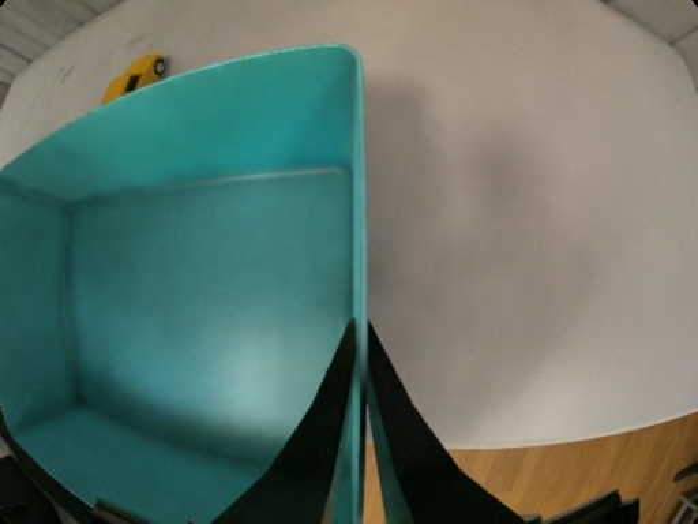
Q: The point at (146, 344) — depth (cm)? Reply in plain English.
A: I'd say 20.2 cm.
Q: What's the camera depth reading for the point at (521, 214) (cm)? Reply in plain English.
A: Looks like 18.0 cm.
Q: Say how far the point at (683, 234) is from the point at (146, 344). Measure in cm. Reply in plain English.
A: ~51.3 cm
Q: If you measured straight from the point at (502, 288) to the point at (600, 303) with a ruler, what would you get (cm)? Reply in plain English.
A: About 9.3 cm, straight-line.
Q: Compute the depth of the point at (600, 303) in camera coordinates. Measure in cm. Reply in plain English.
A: About 17.0 cm.
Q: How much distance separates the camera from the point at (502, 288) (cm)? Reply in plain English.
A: 18.0 cm or so.
